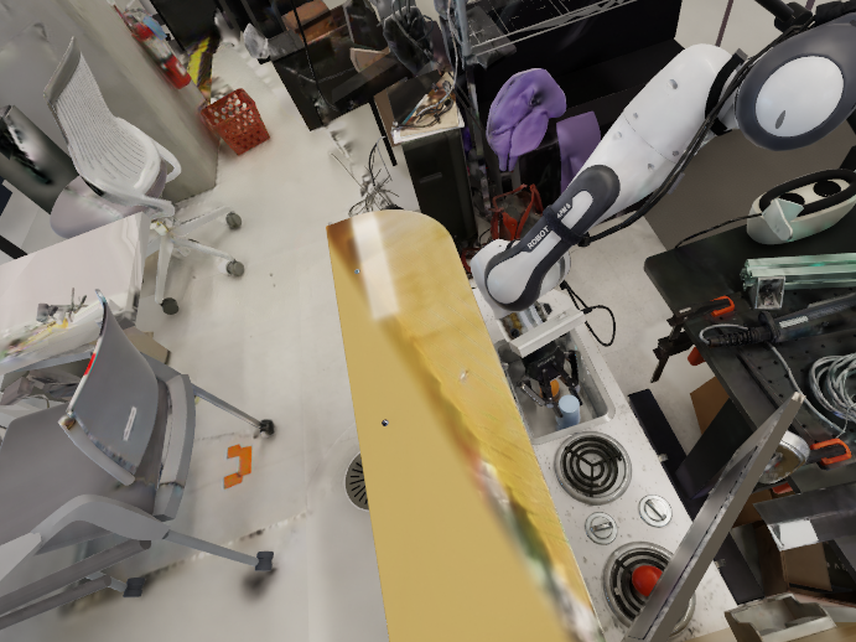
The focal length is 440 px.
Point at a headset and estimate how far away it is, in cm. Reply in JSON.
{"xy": [812, 195], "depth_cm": 76.0}
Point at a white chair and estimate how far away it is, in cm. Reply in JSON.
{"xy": [139, 175], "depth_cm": 177.5}
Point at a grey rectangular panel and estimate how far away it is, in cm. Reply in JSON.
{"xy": [759, 450], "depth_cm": 39.5}
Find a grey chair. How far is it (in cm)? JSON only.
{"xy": [119, 425], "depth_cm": 93.7}
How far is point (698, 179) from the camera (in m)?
1.848
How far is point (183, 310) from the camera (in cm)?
210.9
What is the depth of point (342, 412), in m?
1.643
